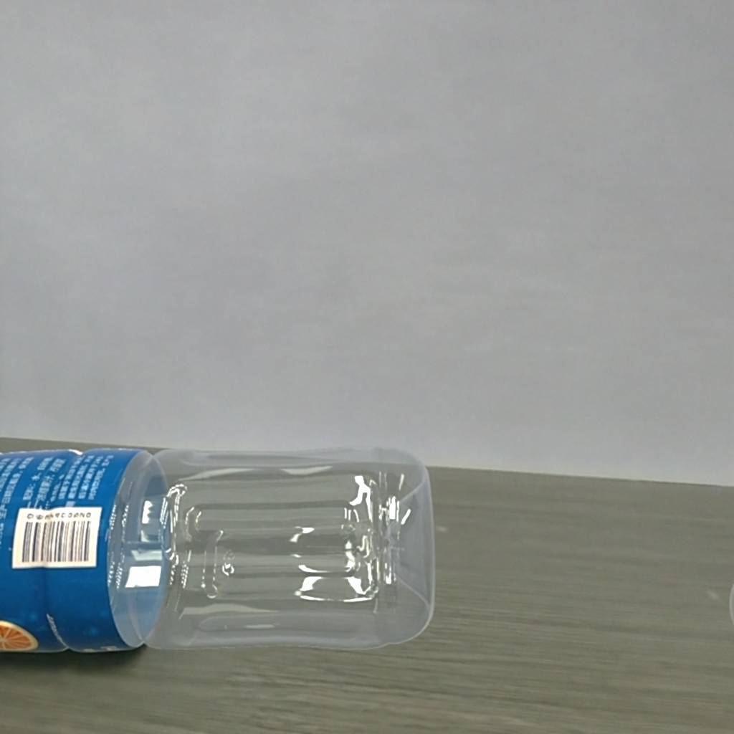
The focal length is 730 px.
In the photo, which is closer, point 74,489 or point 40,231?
point 74,489

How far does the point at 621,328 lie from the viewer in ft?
1.290

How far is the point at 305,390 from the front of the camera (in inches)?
17.08

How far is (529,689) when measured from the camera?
0.222m

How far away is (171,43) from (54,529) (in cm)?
28.8

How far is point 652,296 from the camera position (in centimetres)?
38.6

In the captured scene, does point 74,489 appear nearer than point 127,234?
Yes

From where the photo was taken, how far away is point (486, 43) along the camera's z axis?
369 mm

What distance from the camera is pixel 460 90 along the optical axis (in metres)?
0.377

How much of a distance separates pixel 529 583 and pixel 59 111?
1.168 ft

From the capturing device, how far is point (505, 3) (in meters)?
0.363

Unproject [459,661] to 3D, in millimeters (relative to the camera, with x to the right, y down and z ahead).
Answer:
(30, 94, 235)

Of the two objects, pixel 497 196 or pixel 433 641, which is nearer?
pixel 433 641

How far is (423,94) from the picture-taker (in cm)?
38.0

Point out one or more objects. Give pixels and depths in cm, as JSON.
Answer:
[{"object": "clear bottle", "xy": [368, 551], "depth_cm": 21.1}]

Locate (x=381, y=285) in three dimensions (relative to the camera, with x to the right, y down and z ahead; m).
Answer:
(0.008, -0.046, 0.410)

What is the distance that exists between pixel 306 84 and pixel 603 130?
0.156m

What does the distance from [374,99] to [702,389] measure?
0.234m
